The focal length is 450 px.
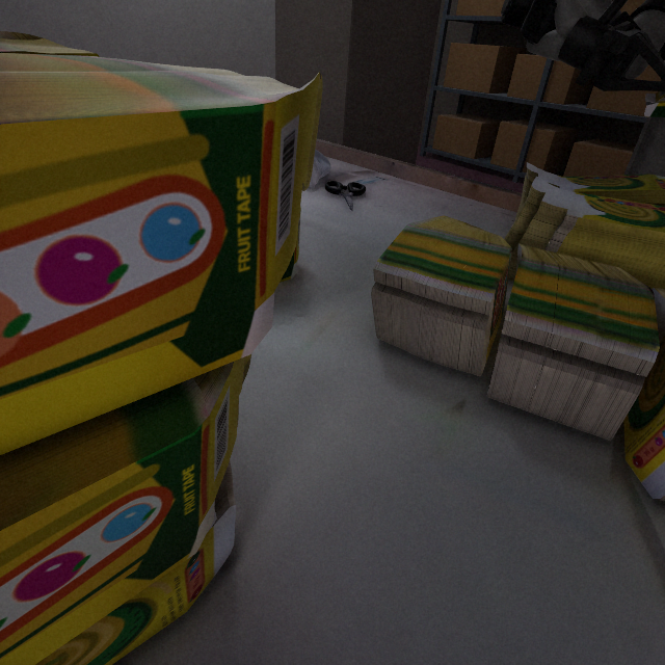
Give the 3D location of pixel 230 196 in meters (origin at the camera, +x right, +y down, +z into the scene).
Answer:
(-0.023, -0.031, 0.102)

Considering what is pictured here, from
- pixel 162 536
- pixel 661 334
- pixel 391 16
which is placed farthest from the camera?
pixel 391 16

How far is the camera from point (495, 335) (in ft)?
1.402

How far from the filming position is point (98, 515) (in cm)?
11.1

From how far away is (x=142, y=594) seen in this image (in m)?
0.171

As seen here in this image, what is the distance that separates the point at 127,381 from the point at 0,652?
0.078 m

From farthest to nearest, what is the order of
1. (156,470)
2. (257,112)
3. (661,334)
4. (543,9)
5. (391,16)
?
(391,16), (543,9), (661,334), (156,470), (257,112)

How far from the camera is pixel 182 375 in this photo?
126mm

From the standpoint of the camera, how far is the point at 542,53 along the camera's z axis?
25.62 inches

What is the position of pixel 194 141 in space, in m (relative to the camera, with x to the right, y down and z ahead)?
(-0.028, -0.038, 0.089)

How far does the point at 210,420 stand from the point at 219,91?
0.090 meters

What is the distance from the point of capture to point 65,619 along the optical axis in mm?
129

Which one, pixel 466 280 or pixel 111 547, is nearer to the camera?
pixel 111 547

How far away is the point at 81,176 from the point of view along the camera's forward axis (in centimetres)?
8.0

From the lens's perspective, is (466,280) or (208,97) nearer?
(208,97)

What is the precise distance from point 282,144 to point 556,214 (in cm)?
46.4

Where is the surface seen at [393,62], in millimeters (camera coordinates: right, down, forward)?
(231, -1023, 1694)

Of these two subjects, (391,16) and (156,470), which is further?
(391,16)

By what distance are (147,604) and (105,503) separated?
97 millimetres

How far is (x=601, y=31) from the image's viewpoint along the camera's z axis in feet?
1.919

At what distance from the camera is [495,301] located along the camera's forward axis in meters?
0.380

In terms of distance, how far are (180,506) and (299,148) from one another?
112 millimetres

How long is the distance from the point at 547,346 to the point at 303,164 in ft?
0.836
